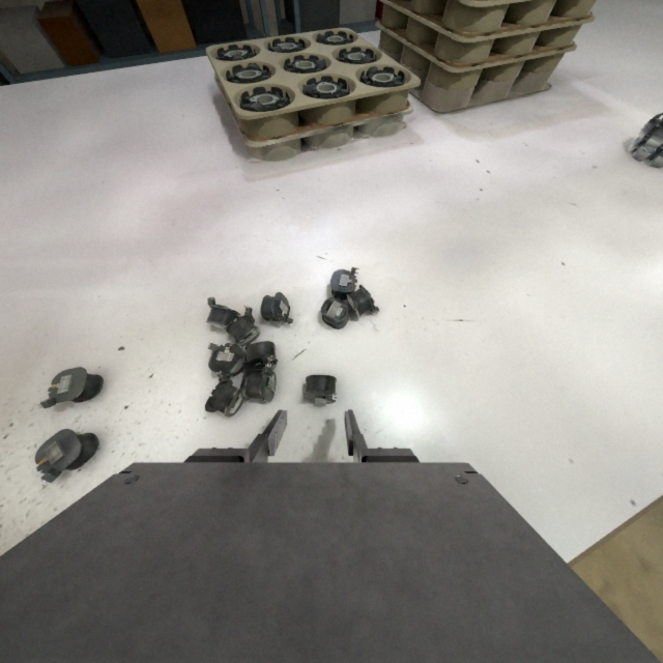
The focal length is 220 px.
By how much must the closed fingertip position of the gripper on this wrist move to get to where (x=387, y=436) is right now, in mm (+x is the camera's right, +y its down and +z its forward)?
(69, 32, 33)

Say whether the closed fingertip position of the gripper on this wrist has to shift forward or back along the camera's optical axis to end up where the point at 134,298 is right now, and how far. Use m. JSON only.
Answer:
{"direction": "forward", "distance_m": 0.102}

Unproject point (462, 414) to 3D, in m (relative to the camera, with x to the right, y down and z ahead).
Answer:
(0.134, 0.085, 0.227)

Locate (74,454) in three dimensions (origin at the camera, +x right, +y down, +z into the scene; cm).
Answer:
(-22.3, 10.6, 19.2)

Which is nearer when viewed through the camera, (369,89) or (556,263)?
(556,263)

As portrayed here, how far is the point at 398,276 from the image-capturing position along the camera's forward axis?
0.302 metres

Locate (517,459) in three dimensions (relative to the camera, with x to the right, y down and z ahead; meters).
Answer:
(0.176, 0.121, 0.210)

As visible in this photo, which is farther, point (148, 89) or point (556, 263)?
point (148, 89)

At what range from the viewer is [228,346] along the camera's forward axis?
235mm

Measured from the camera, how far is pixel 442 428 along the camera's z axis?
22.1cm

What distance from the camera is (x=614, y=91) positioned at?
0.541 meters

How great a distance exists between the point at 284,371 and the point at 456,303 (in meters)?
0.230

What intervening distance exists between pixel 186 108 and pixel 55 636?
0.786 meters

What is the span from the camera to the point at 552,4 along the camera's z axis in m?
0.409

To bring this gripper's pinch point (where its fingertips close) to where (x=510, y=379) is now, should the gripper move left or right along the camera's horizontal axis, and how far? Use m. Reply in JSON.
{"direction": "right", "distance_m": 0.208}

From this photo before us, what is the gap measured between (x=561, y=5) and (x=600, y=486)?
0.834 meters

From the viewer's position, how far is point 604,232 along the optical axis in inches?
13.27

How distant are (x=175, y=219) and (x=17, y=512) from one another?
0.371 meters

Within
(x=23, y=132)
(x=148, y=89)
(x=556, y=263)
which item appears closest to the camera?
(x=556, y=263)

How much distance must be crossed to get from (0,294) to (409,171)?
2.083 feet

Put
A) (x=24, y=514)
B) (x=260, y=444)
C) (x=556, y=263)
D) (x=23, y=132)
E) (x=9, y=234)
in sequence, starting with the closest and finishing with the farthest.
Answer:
(x=260, y=444), (x=24, y=514), (x=556, y=263), (x=9, y=234), (x=23, y=132)

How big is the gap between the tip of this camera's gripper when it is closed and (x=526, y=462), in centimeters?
20.5

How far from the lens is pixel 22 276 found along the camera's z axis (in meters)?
0.303

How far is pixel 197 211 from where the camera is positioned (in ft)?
1.174

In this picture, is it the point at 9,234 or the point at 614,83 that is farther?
the point at 614,83

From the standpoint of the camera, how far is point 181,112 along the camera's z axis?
499 millimetres

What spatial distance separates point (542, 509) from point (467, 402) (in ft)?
0.324
